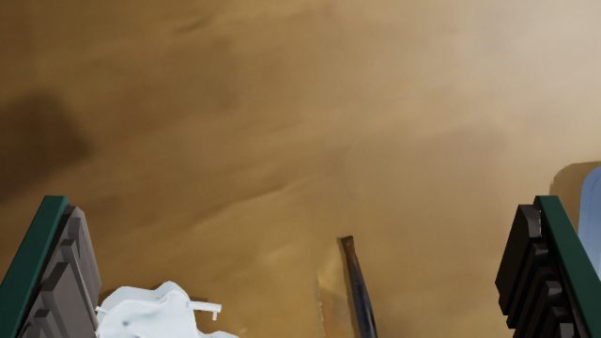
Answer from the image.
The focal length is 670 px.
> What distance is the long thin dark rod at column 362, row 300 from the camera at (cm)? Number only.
26.4
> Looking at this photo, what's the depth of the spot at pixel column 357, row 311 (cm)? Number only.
26.7
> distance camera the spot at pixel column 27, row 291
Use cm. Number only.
10.6
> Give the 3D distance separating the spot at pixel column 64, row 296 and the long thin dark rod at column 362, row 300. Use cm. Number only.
16.9
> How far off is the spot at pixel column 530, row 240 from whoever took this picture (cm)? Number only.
11.6
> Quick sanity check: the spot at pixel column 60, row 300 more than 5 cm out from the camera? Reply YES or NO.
YES.
